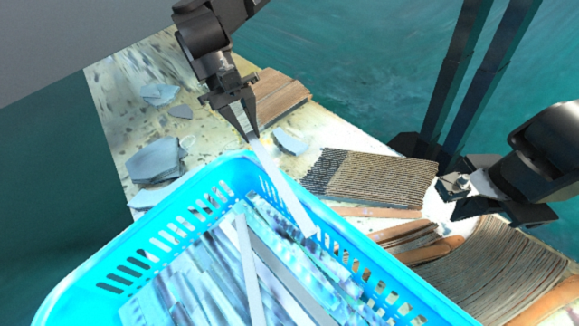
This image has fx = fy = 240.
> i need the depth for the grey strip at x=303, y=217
~323 mm
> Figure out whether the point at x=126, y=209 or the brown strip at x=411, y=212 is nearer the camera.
the brown strip at x=411, y=212
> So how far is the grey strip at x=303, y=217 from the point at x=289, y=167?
~310 mm
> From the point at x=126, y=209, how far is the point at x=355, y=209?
~1952 mm
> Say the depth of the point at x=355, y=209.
~517 mm
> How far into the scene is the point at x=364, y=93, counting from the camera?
~2106 mm
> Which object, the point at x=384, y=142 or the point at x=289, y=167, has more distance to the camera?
the point at x=384, y=142
